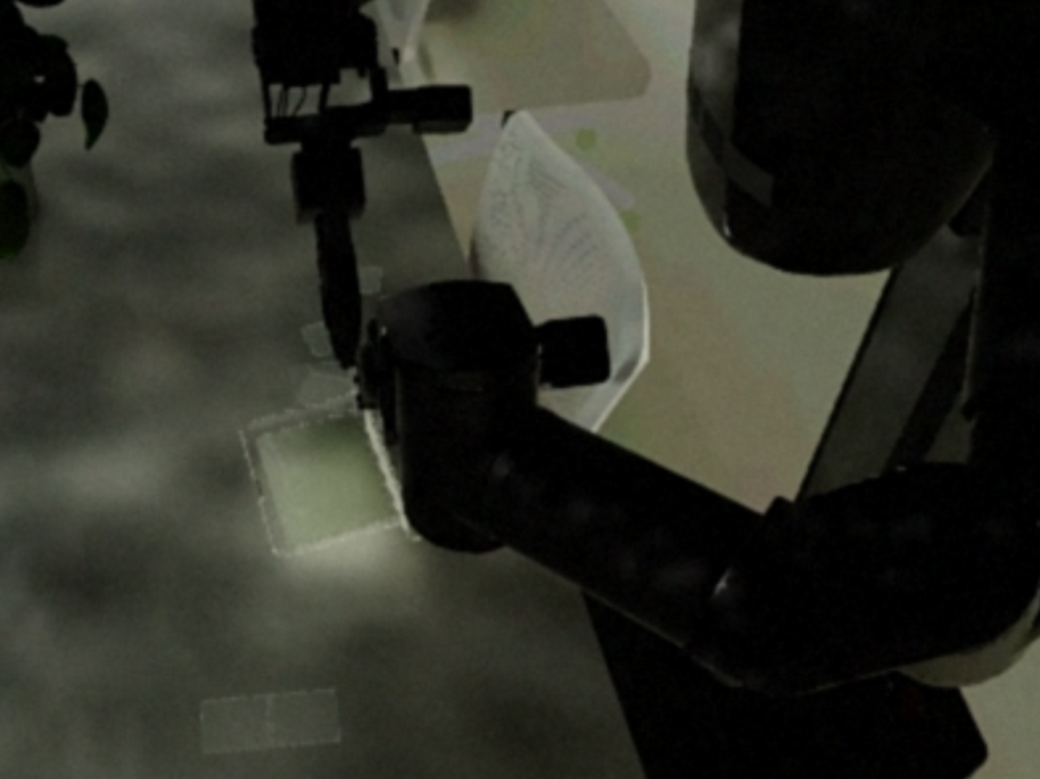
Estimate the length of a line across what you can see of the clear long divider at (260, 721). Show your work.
Real span ≈ 10.7 cm
Opposite edges: (201, 727), (337, 715)
Apparent span = √((337 - 201)² + (727 - 715)²) = 137 px
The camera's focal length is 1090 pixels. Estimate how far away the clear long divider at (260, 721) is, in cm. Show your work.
Depth = focal length × real span / apparent span = 1090 × 10.7 / 137 = 85.1 cm
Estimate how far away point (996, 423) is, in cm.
46.3
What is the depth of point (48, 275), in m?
1.228
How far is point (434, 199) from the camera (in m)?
1.345
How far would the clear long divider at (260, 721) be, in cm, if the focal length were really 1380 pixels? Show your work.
Depth = focal length × real span / apparent span = 1380 × 10.7 / 137 = 107.8 cm
